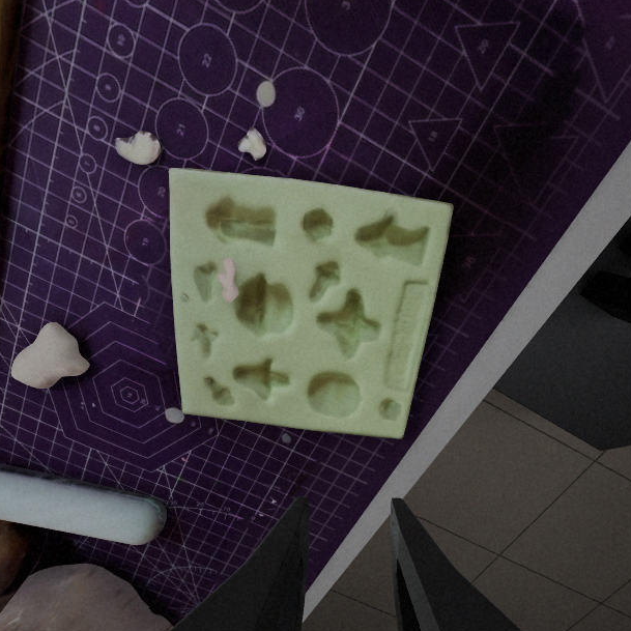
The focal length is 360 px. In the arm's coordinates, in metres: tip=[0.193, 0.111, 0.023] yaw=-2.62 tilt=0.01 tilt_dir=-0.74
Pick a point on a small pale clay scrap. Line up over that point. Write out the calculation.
Small pale clay scrap: pixel (134, 149)
Where the gripper would land: (350, 389)
Error right in the picture ~ -0.087 m
Error up in the picture ~ 0.105 m
Picture right, in the arm's axes = (cos(yaw), sin(yaw)) = (cos(-2.62), sin(-2.62)) = (-0.867, -0.498)
Picture up, in the arm's axes = (-sin(yaw), cos(yaw)) = (0.498, -0.867)
Move = error right * picture right + error up * picture up = -0.087 * (-0.867, -0.498) + 0.105 * (0.498, -0.867) = (0.128, -0.048) m
New position = tip + move = (0.193, 0.111) + (0.128, -0.048) = (0.321, 0.063) m
Length of the move = sqrt(0.128**2 + (-0.048)**2) = 0.137 m
Already lined up (within 0.02 m)? 0.137 >= 0.02, so no
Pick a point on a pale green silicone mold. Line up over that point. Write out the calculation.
Pale green silicone mold: pixel (283, 344)
Where the gripper would land: (350, 389)
Error right in the picture ~ -0.029 m
Error up in the picture ~ 0.025 m
Picture right, in the arm's axes = (cos(yaw), sin(yaw)) = (cos(-2.62), sin(-2.62)) = (-0.867, -0.498)
Picture up, in the arm's axes = (-sin(yaw), cos(yaw)) = (0.498, -0.867)
Move = error right * picture right + error up * picture up = -0.029 * (-0.867, -0.498) + 0.025 * (0.498, -0.867) = (0.038, -0.007) m
New position = tip + move = (0.193, 0.111) + (0.038, -0.007) = (0.231, 0.104) m
Length of the move = sqrt(0.038**2 + (-0.007)**2) = 0.039 m
Already lined up (within 0.02 m)? 0.039 >= 0.02, so no
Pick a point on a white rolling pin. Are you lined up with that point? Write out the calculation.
White rolling pin: pixel (1, 483)
Where the gripper would land: (350, 389)
Error right in the picture ~ -0.187 m
Error up in the picture ~ -0.053 m
Picture right, in the arm's axes = (cos(yaw), sin(yaw)) = (cos(-2.62), sin(-2.62)) = (-0.867, -0.498)
Picture up, in the arm's axes = (-sin(yaw), cos(yaw)) = (0.498, -0.867)
Move = error right * picture right + error up * picture up = -0.187 * (-0.867, -0.498) + (-0.053) * (0.498, -0.867) = (0.136, 0.139) m
New position = tip + move = (0.193, 0.111) + (0.136, 0.139) = (0.329, 0.250) m
Length of the move = sqrt(0.136**2 + 0.139**2) = 0.194 m
Lined up (within 0.02 m)? 0.194 >= 0.02, so no
